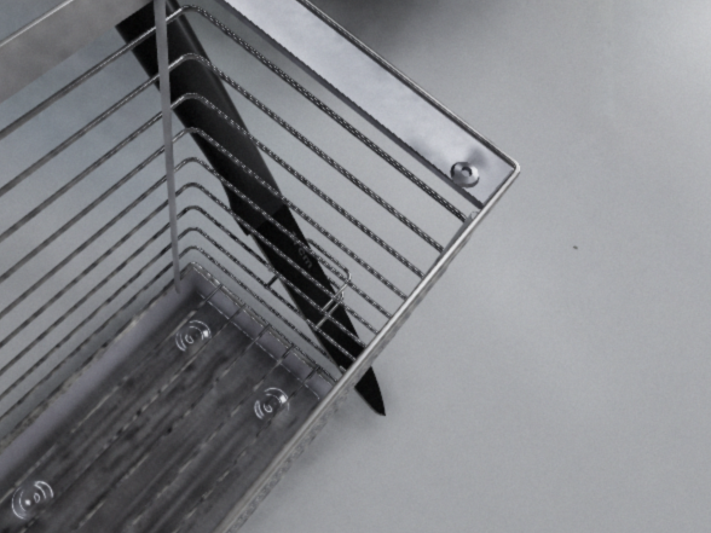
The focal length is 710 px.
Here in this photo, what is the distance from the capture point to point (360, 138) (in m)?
0.183

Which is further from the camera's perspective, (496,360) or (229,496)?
(496,360)

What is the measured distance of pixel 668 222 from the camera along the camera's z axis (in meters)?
0.410

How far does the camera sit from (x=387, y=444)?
34.0 cm

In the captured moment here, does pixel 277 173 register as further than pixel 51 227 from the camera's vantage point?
Yes

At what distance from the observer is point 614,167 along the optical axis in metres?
0.419

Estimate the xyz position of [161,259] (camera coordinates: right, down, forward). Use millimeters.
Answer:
(-97, -4, 355)

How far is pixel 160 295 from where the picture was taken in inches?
12.99

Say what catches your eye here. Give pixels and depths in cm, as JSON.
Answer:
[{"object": "silver wire holder", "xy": [166, 476], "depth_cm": 31.7}]

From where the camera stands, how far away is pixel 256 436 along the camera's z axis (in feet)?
1.017

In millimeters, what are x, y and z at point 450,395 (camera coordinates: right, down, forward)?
(48, 65, 353)

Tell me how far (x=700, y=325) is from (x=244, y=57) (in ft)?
0.975

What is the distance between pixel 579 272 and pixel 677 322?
61 mm

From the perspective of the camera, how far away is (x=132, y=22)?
0.235 metres

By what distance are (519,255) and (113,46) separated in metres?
0.252

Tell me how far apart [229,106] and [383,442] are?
174 millimetres

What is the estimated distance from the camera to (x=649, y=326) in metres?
0.384

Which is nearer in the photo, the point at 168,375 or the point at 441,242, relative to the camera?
the point at 168,375
